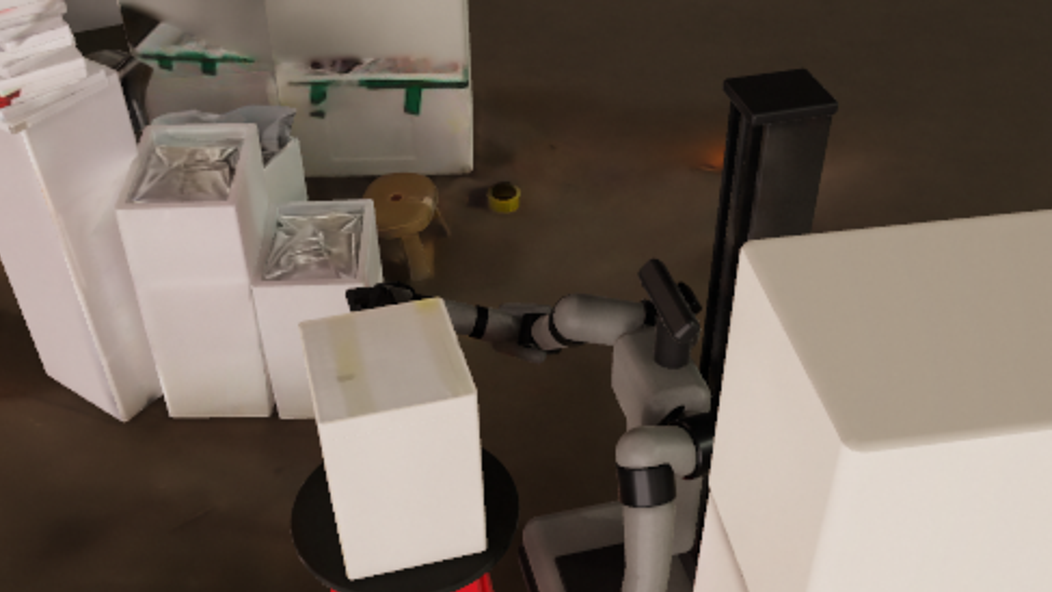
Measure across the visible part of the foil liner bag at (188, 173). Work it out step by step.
Physical size ≈ 21.3 cm
Endpoints: (138, 173), (234, 173)
Apparent size = 234 - 138 = 96 px
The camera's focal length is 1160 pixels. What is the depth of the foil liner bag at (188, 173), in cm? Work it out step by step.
Distance from the camera = focal length · physical size / apparent size = 1160 · 21.3 / 96 = 257.4 cm
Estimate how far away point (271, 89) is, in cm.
365.6
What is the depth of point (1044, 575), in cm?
78.8
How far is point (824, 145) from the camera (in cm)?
162.0
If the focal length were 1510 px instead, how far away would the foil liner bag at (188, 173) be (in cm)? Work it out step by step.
Distance from the camera = focal length · physical size / apparent size = 1510 · 21.3 / 96 = 335.0 cm
